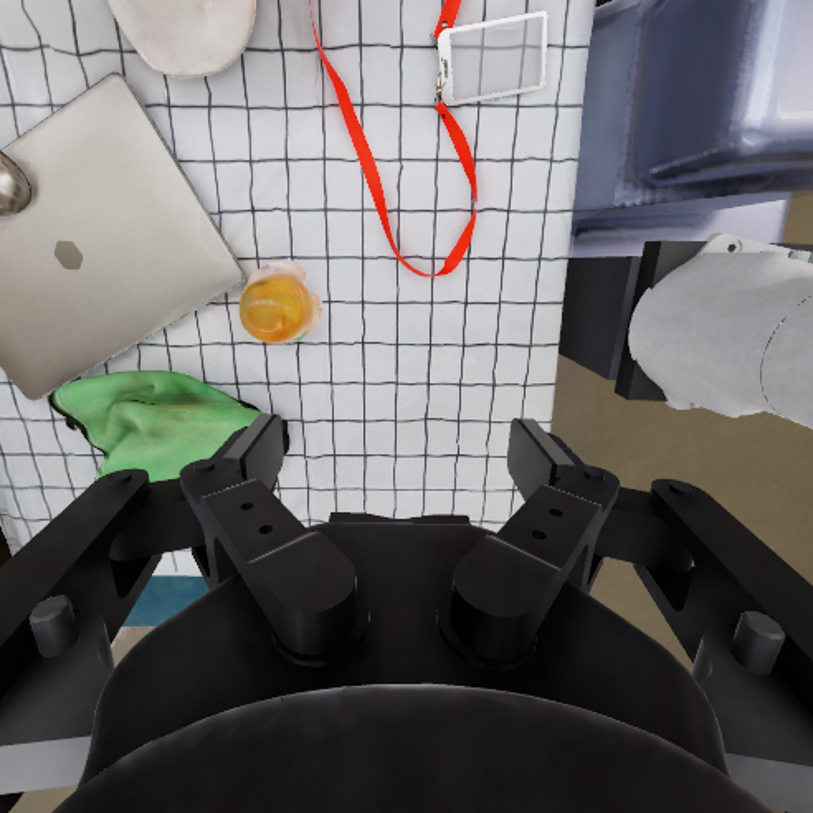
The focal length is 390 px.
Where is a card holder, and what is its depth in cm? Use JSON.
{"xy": [488, 75], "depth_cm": 36.8}
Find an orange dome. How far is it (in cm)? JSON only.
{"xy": [273, 309], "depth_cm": 38.4}
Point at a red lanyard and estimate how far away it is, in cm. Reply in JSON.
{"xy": [369, 171], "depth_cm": 39.6}
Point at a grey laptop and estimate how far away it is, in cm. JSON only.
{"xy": [81, 293], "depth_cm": 42.1}
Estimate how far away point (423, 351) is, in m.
0.451
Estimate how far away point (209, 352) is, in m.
0.455
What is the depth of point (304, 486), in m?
0.505
